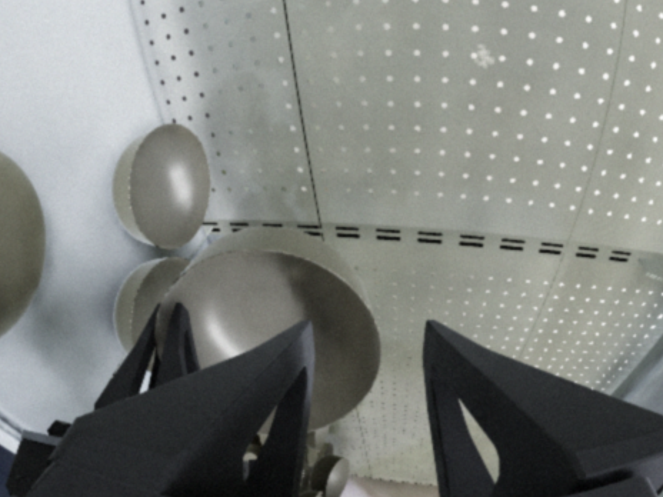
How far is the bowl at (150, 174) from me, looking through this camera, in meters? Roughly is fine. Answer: 0.35 m
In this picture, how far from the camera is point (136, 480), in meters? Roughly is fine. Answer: 0.03 m
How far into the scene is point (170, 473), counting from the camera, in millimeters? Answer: 28 mm
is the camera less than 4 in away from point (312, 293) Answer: No
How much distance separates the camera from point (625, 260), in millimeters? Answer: 343 mm
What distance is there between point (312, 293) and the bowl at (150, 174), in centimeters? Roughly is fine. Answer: 24 cm
